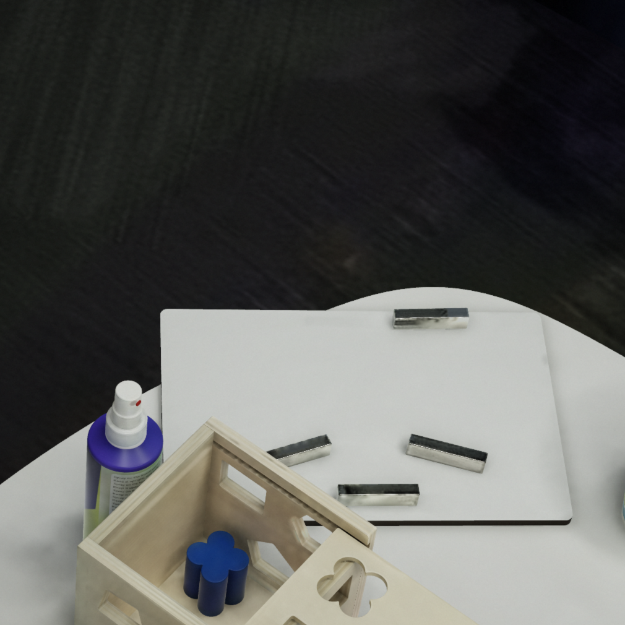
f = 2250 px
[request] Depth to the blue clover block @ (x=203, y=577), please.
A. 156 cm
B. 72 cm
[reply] A
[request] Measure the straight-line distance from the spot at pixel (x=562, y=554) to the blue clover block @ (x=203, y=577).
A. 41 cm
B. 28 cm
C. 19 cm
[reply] B
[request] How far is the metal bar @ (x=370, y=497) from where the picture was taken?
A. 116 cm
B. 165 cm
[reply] B
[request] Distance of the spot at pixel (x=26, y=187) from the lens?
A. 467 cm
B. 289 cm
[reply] B
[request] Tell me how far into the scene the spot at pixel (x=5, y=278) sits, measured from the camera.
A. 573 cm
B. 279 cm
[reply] B
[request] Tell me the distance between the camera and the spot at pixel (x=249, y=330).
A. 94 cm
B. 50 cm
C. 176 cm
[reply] C
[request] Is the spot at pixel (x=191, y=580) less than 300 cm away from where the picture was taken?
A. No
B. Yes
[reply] B
